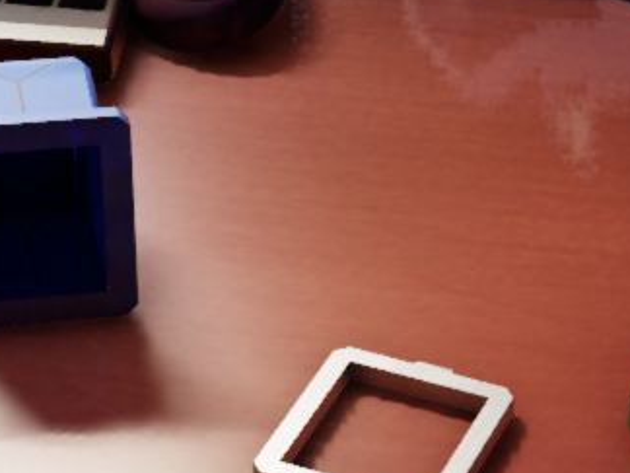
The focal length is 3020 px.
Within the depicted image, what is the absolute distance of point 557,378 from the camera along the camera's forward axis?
0.941 m

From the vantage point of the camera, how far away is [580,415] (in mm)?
925

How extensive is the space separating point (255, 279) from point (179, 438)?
0.086 metres

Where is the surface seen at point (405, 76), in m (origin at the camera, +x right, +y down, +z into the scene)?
(0.033, -0.057, 1.089)

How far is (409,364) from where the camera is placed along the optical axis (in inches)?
36.74

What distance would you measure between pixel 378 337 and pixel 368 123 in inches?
5.00

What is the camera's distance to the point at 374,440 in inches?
35.99

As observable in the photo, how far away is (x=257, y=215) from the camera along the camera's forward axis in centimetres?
101.4

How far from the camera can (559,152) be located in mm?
1048

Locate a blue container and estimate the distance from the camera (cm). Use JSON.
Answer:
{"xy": [53, 205], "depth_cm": 100.8}

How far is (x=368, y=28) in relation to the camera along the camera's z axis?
1.117 meters

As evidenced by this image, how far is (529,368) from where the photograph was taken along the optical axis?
94.5 centimetres

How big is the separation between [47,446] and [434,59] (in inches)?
10.18

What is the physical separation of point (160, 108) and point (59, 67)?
0.092 m

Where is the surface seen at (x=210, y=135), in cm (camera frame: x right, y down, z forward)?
(-3.6, -3.5, 105.5)
